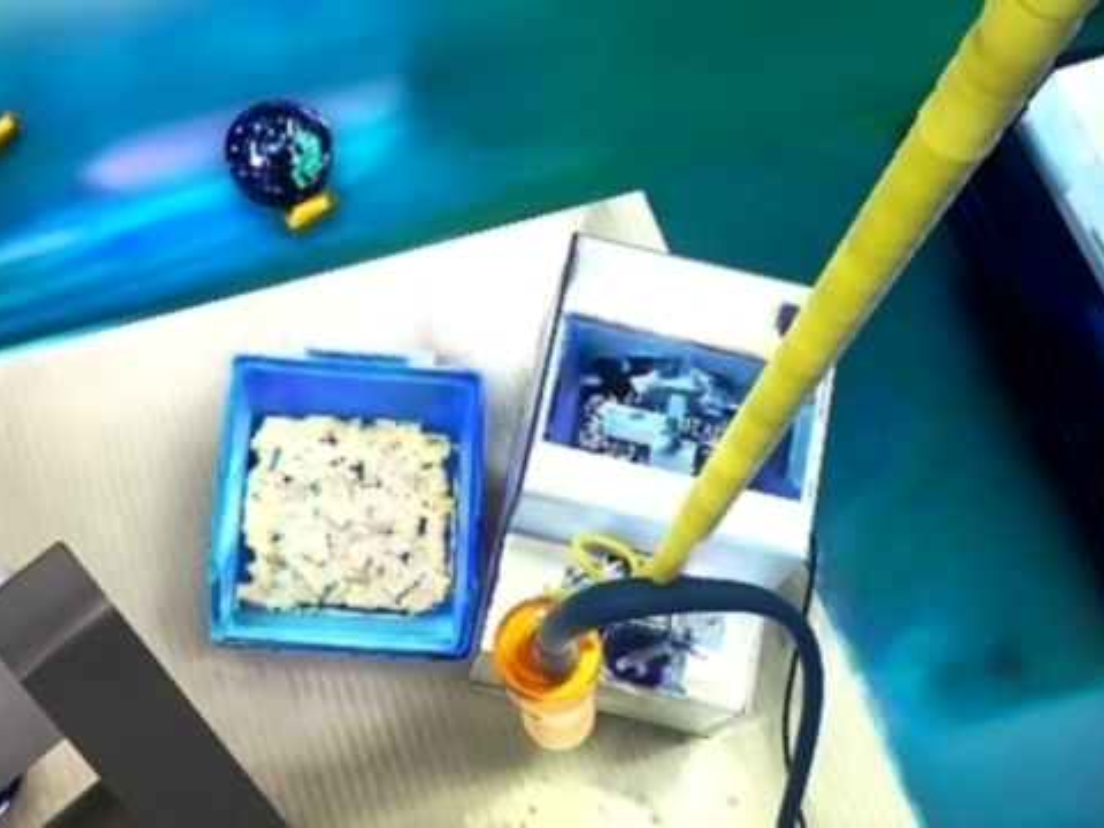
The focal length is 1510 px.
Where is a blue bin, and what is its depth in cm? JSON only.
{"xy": [288, 378], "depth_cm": 70.2}
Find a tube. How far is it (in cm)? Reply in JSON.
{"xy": [838, 304], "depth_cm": 23.1}
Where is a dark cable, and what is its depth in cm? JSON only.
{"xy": [629, 599], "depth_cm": 38.7}
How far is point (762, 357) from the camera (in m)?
0.626
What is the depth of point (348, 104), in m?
0.815
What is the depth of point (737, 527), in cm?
59.9
